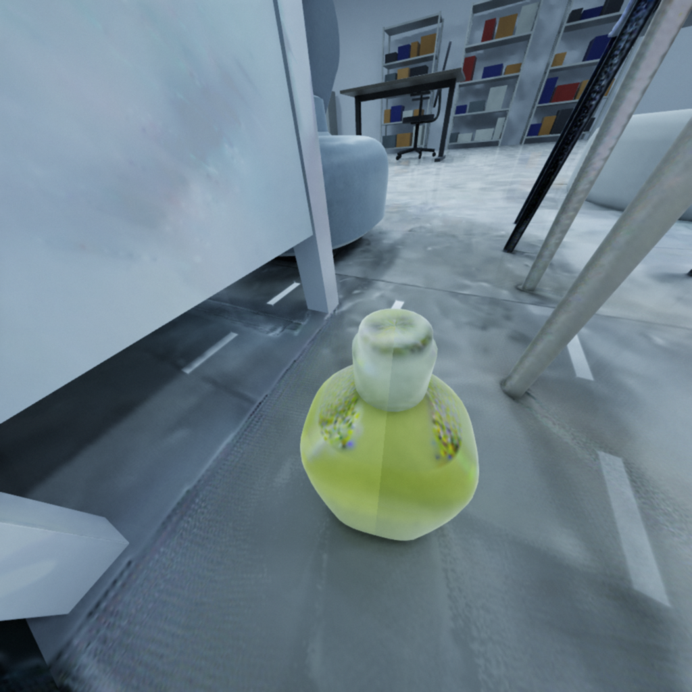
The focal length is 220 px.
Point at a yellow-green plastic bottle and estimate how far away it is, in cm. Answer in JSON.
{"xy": [397, 491], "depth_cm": 9.6}
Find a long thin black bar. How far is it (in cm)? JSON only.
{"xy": [577, 124], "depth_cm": 42.8}
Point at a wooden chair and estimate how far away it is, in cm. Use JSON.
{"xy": [659, 188], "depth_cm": 13.7}
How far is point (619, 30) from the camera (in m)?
0.471
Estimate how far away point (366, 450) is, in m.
0.092
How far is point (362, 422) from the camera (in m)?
0.092
